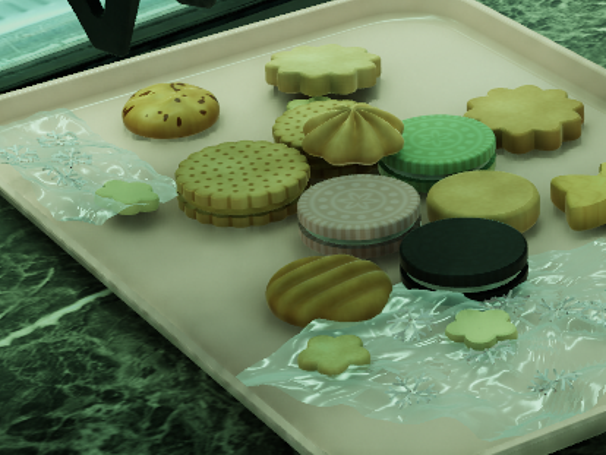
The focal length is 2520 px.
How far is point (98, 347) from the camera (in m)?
0.783
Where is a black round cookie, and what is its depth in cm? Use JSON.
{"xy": [499, 249], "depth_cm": 79.2}
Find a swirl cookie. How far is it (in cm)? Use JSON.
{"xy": [381, 135], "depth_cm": 85.5}
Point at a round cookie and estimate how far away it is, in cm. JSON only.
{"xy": [232, 176], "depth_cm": 85.2}
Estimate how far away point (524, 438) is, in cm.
69.5
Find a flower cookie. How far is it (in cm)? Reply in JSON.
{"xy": [340, 75], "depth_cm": 91.8}
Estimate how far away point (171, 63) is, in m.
0.955
